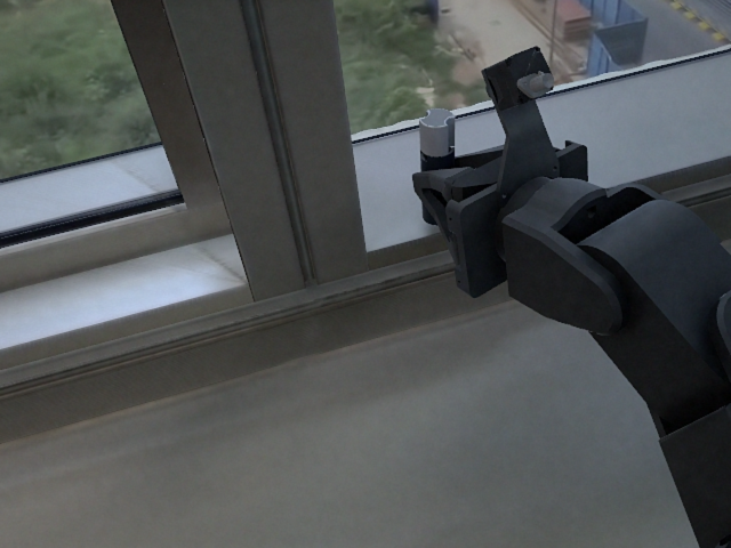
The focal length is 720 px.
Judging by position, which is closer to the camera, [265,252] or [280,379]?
[265,252]

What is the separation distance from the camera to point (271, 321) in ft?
1.777

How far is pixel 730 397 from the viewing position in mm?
329

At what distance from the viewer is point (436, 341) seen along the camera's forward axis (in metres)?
0.656

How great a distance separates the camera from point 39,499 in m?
0.654

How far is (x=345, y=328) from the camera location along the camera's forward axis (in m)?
0.570

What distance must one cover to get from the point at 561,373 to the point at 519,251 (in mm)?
396

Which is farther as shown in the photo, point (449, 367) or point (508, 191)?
point (449, 367)

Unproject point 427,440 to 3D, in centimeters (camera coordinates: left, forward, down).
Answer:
(-6.7, 76.9, 17.9)

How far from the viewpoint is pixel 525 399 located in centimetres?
76.7

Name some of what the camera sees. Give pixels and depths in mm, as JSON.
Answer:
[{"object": "grey notched cylinder", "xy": [439, 130], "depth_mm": 464}]

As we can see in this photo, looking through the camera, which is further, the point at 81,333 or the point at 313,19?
the point at 81,333

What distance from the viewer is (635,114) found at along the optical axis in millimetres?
605

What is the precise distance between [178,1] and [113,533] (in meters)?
0.565

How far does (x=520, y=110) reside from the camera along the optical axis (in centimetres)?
39.9

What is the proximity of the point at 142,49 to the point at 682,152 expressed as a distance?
0.409 metres

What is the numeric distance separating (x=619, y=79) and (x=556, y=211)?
324 mm

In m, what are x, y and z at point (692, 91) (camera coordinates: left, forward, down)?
(-0.284, 0.620, -0.158)
